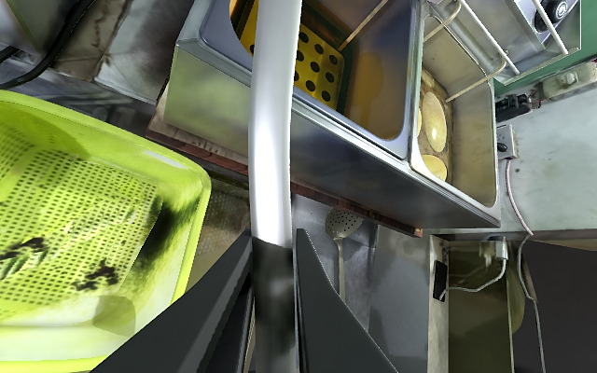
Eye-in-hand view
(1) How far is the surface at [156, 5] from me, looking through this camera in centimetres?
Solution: approximately 35 cm
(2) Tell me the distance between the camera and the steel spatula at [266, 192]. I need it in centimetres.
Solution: approximately 8 cm
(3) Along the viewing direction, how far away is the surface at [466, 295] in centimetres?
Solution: approximately 97 cm
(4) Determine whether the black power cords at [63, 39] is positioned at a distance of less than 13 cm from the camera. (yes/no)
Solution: no
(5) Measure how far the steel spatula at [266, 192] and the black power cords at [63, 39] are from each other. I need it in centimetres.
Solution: approximately 37 cm
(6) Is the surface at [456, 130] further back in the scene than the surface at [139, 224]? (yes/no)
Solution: yes
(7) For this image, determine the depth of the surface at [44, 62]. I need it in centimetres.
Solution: approximately 27 cm
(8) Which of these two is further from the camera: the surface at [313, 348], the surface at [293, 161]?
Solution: the surface at [293, 161]
